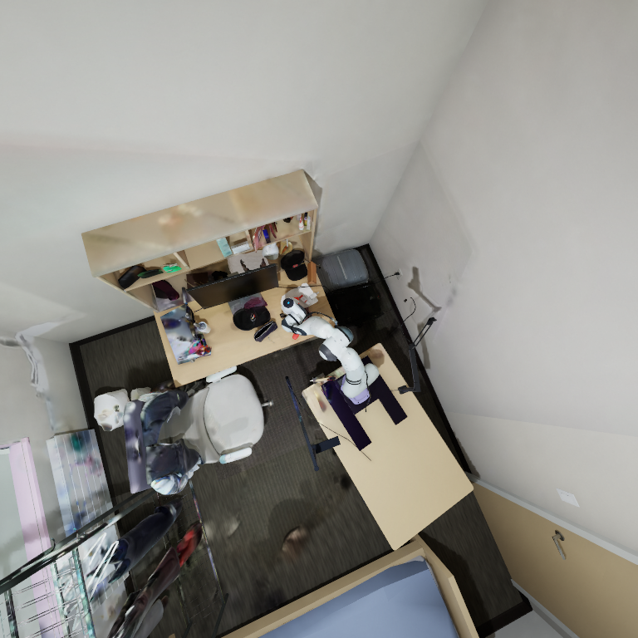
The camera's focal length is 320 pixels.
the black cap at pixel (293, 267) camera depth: 2.4 meters
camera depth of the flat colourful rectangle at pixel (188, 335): 2.2 meters
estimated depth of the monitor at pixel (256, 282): 2.0 meters
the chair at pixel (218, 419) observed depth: 2.4 meters
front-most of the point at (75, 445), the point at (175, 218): the point at (175, 218)
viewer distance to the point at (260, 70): 1.2 meters
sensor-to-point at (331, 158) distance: 1.8 meters
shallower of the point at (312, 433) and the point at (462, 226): the point at (462, 226)
